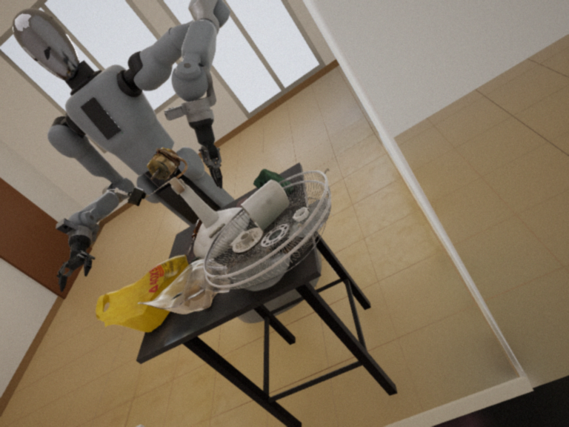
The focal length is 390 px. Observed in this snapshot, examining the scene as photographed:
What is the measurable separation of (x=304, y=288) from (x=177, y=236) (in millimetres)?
693

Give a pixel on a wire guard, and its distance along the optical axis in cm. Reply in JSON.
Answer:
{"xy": [206, 277], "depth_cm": 104.2}

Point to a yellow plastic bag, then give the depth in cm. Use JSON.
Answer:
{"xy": [127, 303], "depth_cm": 115.5}

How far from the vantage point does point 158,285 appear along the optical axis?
1.158 metres

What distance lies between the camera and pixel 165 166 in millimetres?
1227

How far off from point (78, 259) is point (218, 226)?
48.1 centimetres

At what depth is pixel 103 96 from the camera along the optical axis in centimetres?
140.6

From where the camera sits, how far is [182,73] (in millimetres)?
1005

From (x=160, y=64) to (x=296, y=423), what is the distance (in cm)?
140.7

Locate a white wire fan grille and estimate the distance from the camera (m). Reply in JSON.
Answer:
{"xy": [241, 210], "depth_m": 1.249}

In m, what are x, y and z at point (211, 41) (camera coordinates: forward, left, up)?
(1.113, 0.206, 0.486)

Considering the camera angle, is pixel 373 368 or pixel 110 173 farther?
pixel 110 173

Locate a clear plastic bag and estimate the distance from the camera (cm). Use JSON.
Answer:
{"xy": [189, 288], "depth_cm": 105.6}

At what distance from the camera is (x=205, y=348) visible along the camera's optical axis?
1.239 m

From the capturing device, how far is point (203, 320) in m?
1.072

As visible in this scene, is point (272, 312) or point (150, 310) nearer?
point (150, 310)

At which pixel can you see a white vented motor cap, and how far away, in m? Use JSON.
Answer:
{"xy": [246, 236], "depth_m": 1.158}

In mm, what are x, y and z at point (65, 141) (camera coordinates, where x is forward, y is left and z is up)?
(1519, 844, 278)

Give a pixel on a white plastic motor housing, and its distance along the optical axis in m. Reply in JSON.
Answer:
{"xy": [264, 211], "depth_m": 1.108}

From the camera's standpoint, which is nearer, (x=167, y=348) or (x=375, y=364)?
(x=167, y=348)

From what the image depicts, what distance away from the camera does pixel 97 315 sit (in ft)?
3.918

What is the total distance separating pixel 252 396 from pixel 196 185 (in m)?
0.854

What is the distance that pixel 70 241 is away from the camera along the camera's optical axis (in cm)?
138.5
